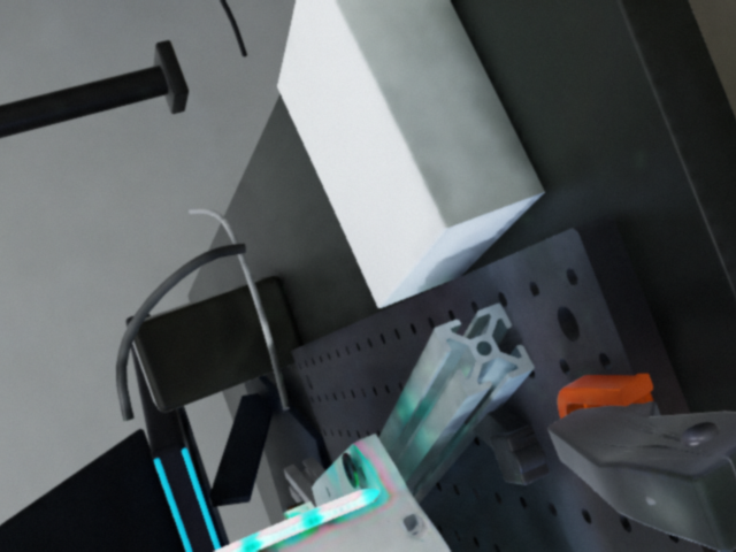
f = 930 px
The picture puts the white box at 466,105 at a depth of 0.286 meters.
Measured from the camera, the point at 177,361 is 0.666 meters away.
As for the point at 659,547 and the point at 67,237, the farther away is the point at 67,237.
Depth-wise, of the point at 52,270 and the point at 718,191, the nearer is the point at 718,191.
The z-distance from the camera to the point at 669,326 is 0.246 meters.
